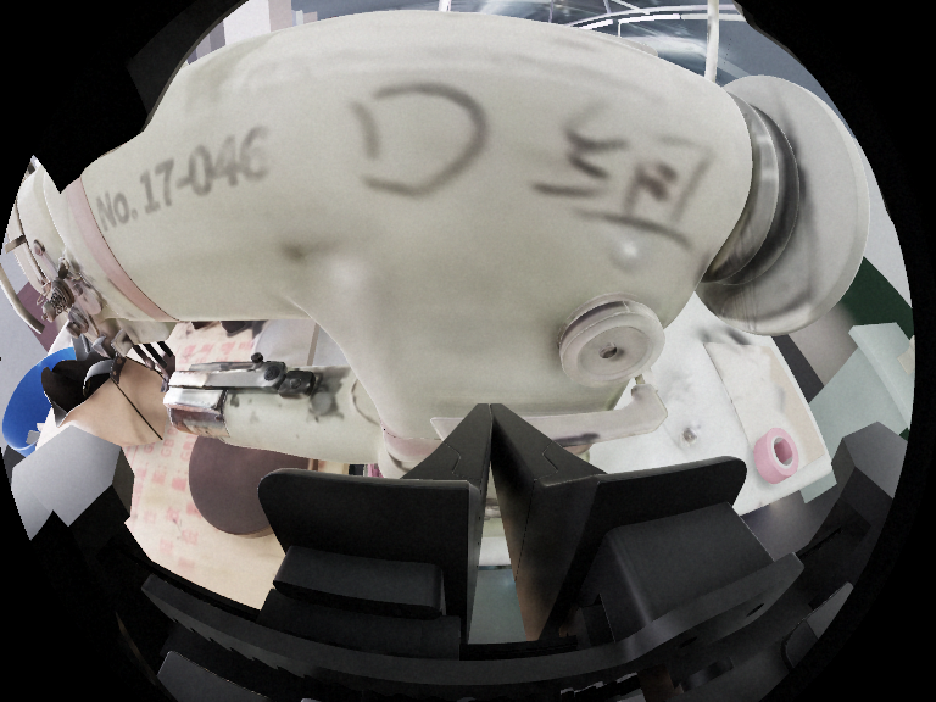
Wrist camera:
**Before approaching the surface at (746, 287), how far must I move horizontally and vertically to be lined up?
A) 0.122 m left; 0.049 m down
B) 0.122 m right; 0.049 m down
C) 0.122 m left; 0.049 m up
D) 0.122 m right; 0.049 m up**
D

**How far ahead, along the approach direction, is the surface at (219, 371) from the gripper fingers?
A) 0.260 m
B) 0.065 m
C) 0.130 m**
C

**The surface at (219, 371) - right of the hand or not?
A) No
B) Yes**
A

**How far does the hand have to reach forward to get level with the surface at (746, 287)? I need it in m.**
0.018 m.

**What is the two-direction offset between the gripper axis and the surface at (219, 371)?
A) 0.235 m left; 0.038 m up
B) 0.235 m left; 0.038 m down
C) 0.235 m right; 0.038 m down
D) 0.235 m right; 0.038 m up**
B

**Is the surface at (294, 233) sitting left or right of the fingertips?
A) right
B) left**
B

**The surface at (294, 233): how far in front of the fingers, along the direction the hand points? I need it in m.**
0.006 m.

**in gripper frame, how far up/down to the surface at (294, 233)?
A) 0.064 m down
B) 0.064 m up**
B

